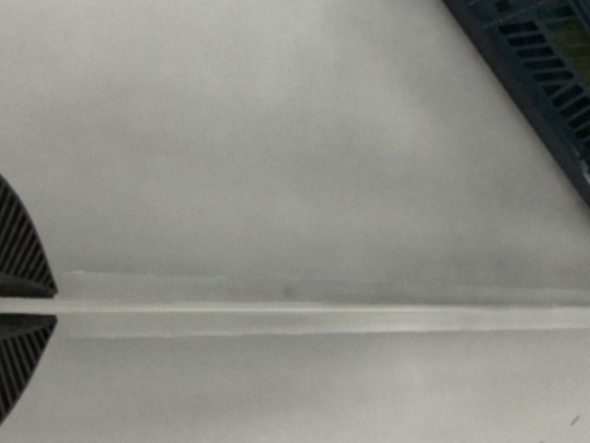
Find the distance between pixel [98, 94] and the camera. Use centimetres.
25.9 centimetres.
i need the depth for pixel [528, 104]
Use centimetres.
40.0 centimetres.
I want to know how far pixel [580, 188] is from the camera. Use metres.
0.431 metres.
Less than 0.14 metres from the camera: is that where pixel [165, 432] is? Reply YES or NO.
NO.
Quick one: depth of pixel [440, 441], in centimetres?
35.0 centimetres.
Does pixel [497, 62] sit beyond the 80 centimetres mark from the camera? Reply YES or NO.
NO.
